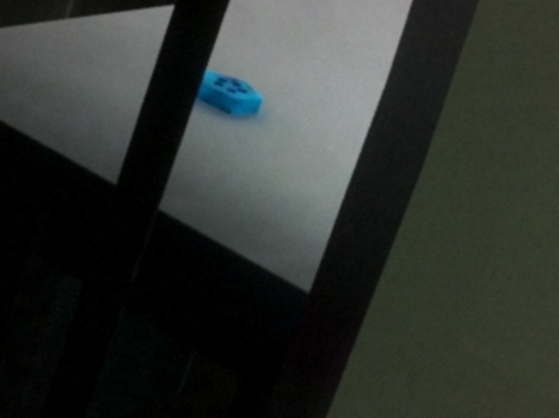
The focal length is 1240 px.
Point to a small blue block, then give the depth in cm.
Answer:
(216, 85), 63.0 cm

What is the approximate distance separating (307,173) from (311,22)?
11.35 inches

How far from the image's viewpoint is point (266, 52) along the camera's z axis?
75.0 cm

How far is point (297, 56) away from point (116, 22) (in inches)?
4.86

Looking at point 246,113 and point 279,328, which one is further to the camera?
point 246,113

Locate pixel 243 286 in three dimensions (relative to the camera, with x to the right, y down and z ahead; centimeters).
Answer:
(-1.4, 3.0, 48.5)

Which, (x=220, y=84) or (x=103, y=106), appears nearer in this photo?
(x=103, y=106)

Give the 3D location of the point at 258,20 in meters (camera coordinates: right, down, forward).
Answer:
(-0.014, -0.124, 0.811)

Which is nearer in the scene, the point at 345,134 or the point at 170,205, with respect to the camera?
the point at 170,205

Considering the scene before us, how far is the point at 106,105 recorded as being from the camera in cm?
57.8

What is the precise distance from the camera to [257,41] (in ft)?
2.510

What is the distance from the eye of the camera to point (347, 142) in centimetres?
64.9

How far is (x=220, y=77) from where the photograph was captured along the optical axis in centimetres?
64.4

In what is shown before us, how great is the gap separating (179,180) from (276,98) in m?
0.161

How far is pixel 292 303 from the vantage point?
1.565 feet

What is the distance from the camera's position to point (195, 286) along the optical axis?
49.5 cm

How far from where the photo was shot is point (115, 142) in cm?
54.1

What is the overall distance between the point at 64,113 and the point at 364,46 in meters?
0.338
